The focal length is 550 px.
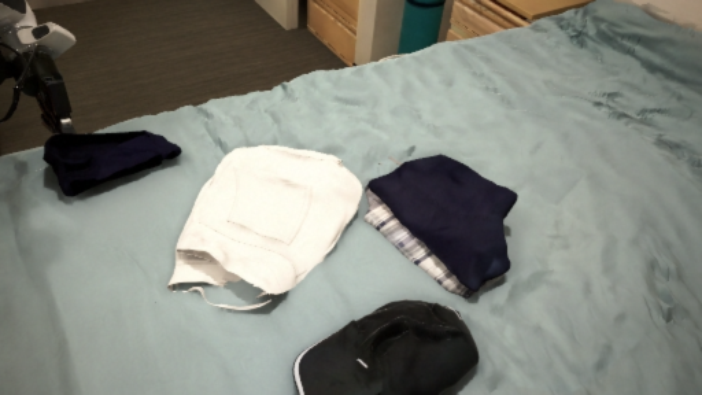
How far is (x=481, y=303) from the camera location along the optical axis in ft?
2.804

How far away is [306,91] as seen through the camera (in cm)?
125.1

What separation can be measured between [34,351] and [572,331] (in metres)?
0.762

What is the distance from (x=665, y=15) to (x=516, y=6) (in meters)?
0.555

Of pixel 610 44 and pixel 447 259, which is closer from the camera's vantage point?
pixel 447 259

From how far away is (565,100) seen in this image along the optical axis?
1299 millimetres

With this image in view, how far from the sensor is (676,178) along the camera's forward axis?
1093mm

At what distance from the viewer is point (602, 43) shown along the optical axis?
60.27 inches

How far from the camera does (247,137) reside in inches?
43.86

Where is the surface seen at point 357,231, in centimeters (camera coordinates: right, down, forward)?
(1.1, 5.9, 95.4)

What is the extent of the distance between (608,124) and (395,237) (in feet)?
2.081

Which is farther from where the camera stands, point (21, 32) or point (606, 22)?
point (606, 22)

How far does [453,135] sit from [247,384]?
695 mm

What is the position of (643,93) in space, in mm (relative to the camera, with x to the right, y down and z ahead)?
(732, -259, 1366)

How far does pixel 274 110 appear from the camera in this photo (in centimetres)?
117.3

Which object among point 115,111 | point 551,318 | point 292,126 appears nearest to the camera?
point 551,318

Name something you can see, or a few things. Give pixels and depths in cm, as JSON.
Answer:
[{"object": "dark navy garment", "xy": [132, 151], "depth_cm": 101.1}]

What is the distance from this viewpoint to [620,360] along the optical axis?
790 mm
